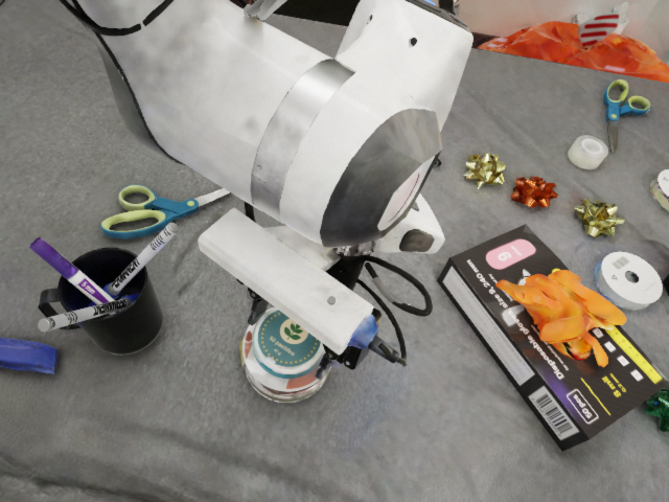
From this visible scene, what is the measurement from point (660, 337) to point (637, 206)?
0.755 feet

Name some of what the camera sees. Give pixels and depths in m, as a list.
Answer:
- gold bow [490, 169]: 0.744 m
- translucent tape roll [584, 157]: 0.775 m
- white ribbon spool [617, 274]: 0.651 m
- marker [136, 263]: 0.475 m
- orange glove [571, 300]: 0.527 m
- blue box cutter [16, 350]: 0.519 m

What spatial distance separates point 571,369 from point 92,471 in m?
0.507

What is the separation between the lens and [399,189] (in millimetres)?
254

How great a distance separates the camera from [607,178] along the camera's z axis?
785mm

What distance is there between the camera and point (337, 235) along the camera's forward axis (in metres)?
0.251

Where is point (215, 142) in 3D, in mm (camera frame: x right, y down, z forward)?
(-61, -56, 248)

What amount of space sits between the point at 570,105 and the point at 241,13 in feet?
2.638

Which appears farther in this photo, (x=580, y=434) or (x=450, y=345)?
(x=450, y=345)

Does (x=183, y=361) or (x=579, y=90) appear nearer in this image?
(x=183, y=361)

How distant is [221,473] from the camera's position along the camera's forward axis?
47.8 cm

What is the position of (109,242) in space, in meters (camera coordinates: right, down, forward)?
(-0.292, -0.012, 0.621)

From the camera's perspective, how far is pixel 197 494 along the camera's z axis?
0.467 metres

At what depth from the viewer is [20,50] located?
0.812 meters

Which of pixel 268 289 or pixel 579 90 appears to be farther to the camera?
pixel 579 90

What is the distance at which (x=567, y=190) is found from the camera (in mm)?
759

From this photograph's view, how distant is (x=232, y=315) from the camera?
1.908 ft

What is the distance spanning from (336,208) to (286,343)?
0.290 m
